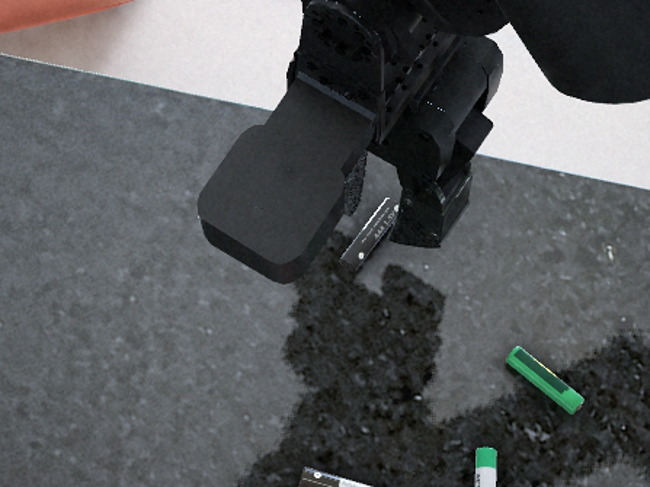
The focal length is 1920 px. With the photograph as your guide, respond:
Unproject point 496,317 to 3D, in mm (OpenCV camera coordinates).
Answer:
(89, 38, 990)

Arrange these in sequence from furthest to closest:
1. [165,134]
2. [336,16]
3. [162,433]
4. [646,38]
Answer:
[165,134], [162,433], [336,16], [646,38]

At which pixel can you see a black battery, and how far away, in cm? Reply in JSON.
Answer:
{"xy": [380, 226], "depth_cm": 99.8}

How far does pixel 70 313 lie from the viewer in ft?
3.234

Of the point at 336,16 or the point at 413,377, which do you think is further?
the point at 413,377

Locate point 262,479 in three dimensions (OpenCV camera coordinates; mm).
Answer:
(-31, 117, 953)

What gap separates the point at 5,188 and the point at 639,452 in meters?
0.356

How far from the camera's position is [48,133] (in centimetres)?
102.6

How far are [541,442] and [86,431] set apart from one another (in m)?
0.228

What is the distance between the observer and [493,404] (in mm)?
971

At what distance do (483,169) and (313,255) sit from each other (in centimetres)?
27.5

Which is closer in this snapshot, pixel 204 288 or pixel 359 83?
pixel 359 83

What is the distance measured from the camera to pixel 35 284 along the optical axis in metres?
0.992

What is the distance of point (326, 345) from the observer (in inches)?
38.67

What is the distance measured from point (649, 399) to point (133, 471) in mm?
263

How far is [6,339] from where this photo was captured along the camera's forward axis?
0.979m

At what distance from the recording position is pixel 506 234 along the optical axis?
1.009 meters

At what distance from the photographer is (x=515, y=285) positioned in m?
0.998
